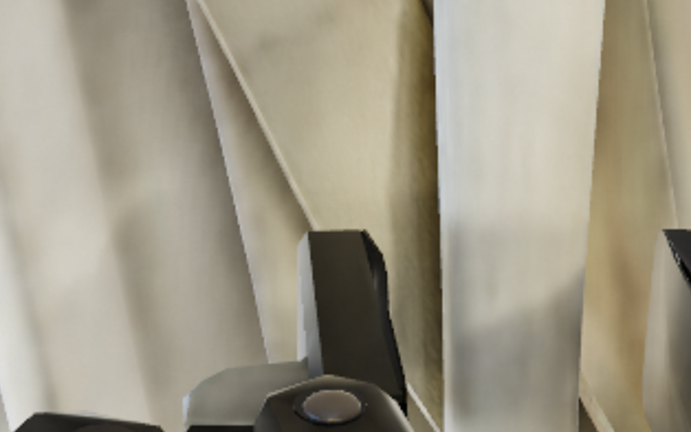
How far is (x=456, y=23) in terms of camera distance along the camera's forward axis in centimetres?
16.9

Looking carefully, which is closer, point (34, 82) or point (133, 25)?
point (34, 82)

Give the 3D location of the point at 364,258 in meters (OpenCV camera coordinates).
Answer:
(0.002, 0.004, 0.161)

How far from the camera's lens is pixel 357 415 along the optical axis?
124 millimetres

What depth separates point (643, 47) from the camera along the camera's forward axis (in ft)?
0.665

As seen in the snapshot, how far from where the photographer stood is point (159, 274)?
0.214 metres

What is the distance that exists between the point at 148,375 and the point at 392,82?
6.2 cm

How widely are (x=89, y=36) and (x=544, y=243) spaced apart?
67 mm

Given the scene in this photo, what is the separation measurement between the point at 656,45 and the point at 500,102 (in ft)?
0.144

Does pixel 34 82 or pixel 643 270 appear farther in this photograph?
pixel 643 270

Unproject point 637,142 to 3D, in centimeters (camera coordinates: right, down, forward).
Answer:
(3.7, -1.0, 20.7)

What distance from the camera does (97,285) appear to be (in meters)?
0.198

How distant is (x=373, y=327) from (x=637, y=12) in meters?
0.074

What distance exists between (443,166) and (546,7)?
0.020m

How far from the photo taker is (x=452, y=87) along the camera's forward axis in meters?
0.169

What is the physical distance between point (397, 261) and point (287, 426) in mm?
63

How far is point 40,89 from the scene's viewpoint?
0.182m

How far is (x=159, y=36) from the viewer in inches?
8.00

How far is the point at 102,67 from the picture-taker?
203mm

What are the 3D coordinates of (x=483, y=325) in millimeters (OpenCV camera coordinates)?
(15, 12, 172)
